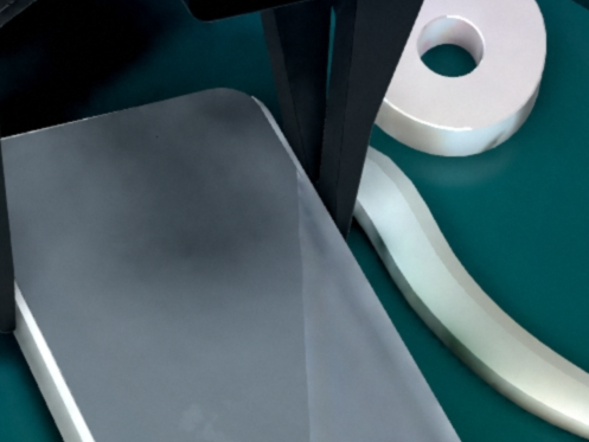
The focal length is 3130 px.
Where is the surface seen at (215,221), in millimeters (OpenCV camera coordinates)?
(-18, 0, 701)

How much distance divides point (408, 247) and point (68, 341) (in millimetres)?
93

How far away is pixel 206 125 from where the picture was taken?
721 millimetres

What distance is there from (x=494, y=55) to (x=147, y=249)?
4.75 inches

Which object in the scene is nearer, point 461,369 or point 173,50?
point 461,369

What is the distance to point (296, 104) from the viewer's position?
2.345ft

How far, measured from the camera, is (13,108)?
75.1cm

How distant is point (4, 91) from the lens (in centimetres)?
75.5

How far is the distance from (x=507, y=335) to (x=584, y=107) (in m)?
0.09

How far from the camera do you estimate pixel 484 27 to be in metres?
0.77

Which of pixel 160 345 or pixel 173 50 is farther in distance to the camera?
pixel 173 50

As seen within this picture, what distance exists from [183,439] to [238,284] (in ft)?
0.15

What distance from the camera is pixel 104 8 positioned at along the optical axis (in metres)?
0.78

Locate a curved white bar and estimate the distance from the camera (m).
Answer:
(396,232), 0.727 m

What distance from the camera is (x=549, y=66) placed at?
2.570 feet

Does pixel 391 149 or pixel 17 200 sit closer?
pixel 17 200

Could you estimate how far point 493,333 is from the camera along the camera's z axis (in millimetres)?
710

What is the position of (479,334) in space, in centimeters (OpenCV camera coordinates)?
(4.2, 2.6, 71.0)
